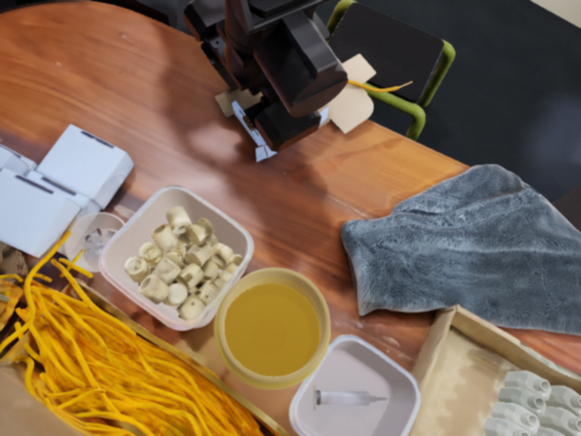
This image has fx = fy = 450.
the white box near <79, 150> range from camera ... 49.5 cm
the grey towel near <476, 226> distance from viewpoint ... 50.5 cm
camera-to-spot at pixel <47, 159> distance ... 49.0 cm
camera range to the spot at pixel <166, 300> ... 43.7 cm
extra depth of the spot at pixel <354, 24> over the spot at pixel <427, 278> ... 42.4 cm
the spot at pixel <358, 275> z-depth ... 46.8 cm
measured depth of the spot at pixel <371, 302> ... 46.6 cm
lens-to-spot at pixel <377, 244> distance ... 49.5 cm
